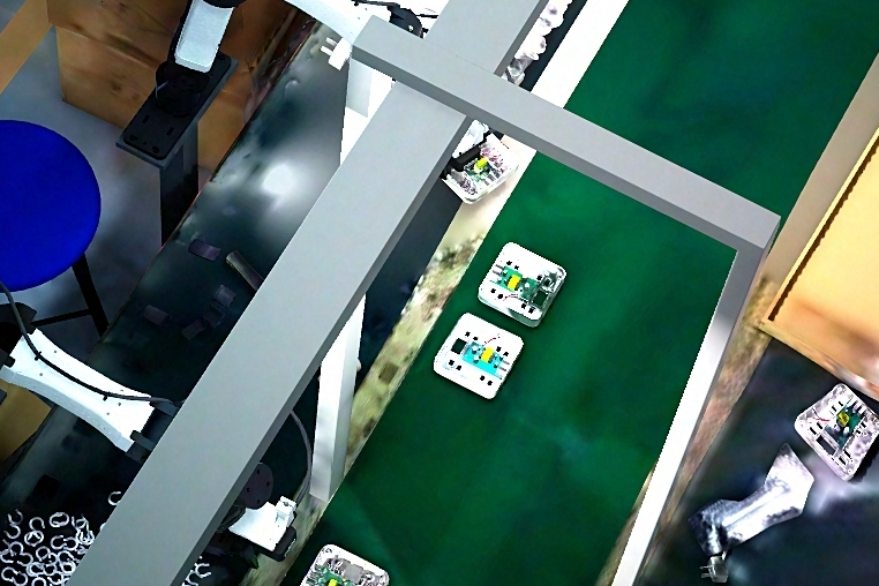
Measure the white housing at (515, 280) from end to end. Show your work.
Real size ≈ 9.9 cm
Edges: (490, 268), (552, 300)
Size in pixels = sqrt((552 - 490)^2 + (300 - 268)^2) = 70 px
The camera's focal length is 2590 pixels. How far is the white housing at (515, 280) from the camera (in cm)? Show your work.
Distance from the camera = focal length * real size / size in pixels = 2590 * 9.9 / 70 = 366.3 cm
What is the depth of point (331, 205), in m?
2.472
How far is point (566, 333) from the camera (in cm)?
367.4
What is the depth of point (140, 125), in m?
3.737
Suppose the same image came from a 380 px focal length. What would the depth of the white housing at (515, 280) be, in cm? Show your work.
Distance from the camera = focal length * real size / size in pixels = 380 * 9.9 / 70 = 53.7 cm
